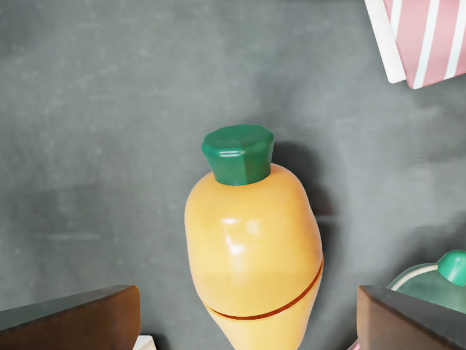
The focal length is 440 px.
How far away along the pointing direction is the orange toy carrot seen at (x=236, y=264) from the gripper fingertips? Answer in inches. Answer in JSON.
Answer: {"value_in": 0.7}
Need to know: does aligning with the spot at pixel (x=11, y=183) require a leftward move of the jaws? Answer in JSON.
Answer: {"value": true}
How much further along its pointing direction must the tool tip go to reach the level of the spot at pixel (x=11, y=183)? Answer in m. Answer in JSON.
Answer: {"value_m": 0.101}
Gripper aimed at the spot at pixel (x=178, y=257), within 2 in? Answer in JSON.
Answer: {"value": true}
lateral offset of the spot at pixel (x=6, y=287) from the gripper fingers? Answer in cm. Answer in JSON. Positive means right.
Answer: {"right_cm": -13.0}
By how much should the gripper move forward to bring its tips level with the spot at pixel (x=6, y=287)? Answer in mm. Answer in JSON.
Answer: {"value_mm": 118}
